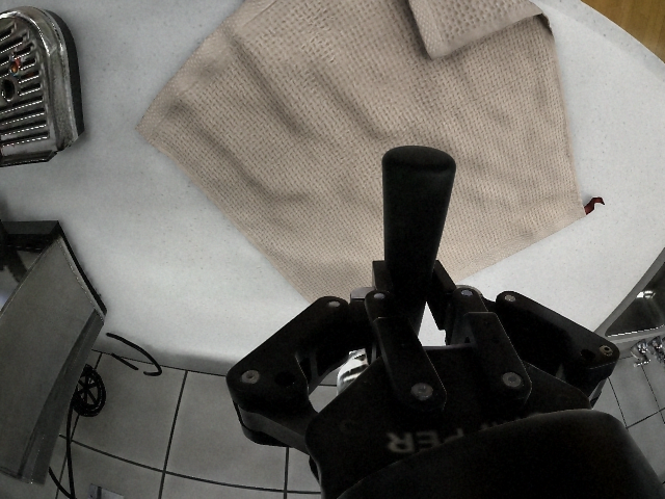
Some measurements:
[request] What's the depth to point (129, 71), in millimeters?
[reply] Somewhere near 197 mm.
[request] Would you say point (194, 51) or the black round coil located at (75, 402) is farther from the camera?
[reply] It's the black round coil located at (75, 402).
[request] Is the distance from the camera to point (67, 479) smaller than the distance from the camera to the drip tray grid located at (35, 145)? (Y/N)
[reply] N.
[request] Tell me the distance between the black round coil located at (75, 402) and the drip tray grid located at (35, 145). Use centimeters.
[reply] My estimate is 42.6 cm.
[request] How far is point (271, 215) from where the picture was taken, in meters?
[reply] Point (271, 215) sits about 0.297 m away.
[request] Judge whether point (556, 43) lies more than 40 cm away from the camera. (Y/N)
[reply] N.
